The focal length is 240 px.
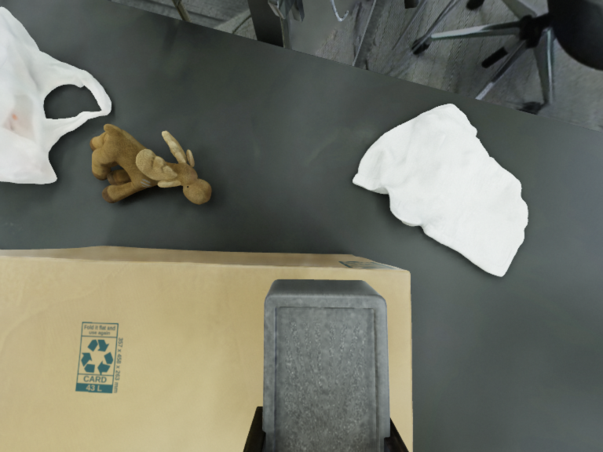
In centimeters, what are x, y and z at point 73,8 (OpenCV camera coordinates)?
(-46.0, -43.9, 49.2)

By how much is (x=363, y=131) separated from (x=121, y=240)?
49.6cm

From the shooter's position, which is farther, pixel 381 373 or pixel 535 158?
pixel 535 158

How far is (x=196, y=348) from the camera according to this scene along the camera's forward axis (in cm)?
18.1

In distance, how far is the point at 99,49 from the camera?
1.588ft

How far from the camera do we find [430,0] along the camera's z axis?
4.075 ft

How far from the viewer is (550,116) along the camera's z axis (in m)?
1.176

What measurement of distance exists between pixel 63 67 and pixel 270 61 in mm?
399

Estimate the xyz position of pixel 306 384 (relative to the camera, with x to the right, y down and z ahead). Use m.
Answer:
(0.002, 0.063, 0.096)

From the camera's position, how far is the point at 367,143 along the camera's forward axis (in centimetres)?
45.5

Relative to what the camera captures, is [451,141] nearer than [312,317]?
No

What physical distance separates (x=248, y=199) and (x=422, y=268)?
13.35 inches

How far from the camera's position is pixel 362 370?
0.096 meters

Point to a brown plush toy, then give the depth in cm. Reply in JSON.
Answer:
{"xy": [113, 143], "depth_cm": 39.1}

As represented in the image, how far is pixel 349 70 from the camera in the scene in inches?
18.35

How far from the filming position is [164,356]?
18.2 centimetres

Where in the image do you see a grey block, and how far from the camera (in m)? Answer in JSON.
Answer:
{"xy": [313, 322], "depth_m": 0.098}

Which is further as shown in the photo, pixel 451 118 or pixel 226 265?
pixel 451 118

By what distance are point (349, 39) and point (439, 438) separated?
4.008ft
